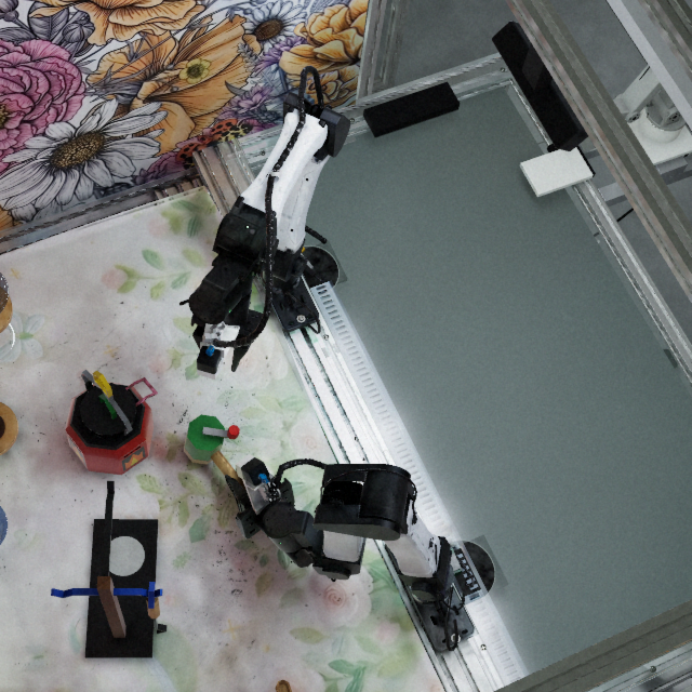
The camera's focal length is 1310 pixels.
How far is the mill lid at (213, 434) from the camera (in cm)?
218.3
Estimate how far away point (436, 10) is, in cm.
365.1
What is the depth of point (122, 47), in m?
2.12
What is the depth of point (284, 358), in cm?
230.6
